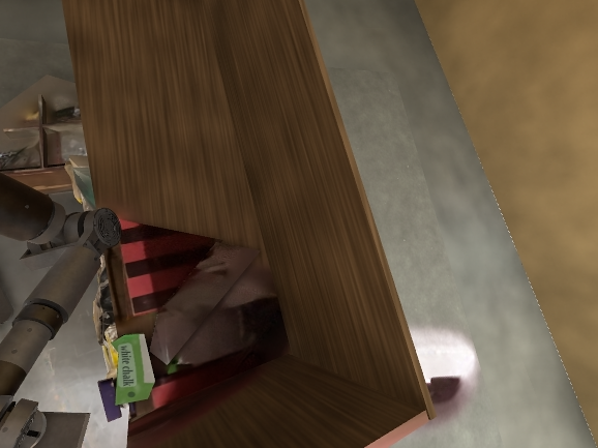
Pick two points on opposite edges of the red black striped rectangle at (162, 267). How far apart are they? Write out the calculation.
True size ≈ 19.3 cm
Endpoints: (154, 312), (170, 229)
Size in pixels = √((170 − 154)² + (312 − 229)²) = 85 px
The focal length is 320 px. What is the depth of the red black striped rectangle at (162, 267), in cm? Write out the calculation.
Distance from the camera = focal length × true size / size in pixels = 320 × 19.3 / 85 = 72.7 cm
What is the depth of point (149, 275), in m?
0.751
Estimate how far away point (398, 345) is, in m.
0.471
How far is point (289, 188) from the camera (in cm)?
69.6
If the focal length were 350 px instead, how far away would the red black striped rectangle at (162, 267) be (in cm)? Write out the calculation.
Distance from the camera = focal length × true size / size in pixels = 350 × 19.3 / 85 = 79.5 cm
